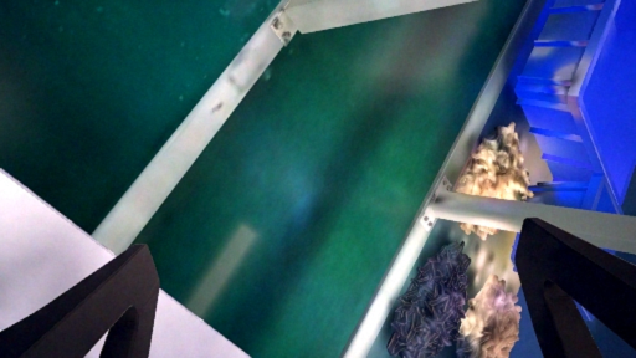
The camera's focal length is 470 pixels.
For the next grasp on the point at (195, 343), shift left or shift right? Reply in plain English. In the photo, the point at (195, 343) is found to the left of the gripper.
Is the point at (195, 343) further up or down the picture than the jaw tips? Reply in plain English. In the picture, the point at (195, 343) appears further down.
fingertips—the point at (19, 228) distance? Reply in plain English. Measured at the fingertips, my distance to the point at (19, 228) is 11.2 cm.
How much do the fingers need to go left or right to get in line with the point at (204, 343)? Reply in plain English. Compared with the fingertips, the point at (204, 343) sits off to the side by 5.3 cm to the left.
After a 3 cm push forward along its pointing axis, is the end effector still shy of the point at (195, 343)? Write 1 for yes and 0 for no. 1
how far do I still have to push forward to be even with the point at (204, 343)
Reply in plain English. Only counting the approach direction, the point at (204, 343) is forward of the fingertip plane by 4.6 cm.
